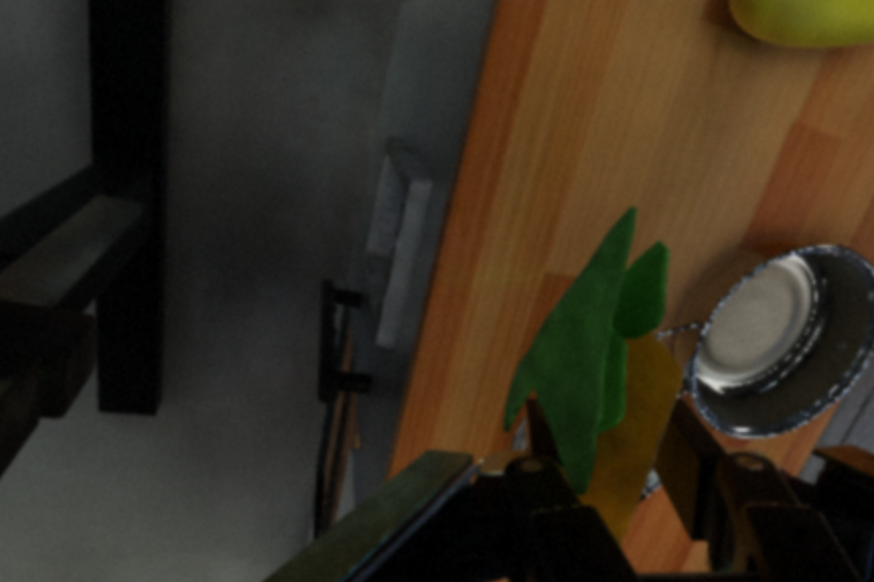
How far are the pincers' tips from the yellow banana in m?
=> 0.178 m
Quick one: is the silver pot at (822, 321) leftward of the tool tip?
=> no
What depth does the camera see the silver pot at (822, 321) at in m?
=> 0.305 m
